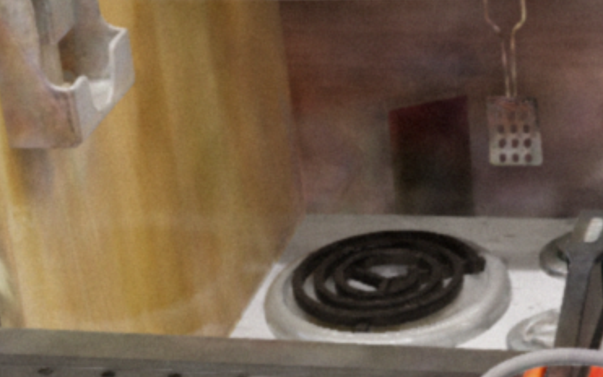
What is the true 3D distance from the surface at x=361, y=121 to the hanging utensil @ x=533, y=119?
0.13 meters
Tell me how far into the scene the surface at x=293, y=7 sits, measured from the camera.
1.36 meters
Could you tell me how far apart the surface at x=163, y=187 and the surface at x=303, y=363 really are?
0.32 meters
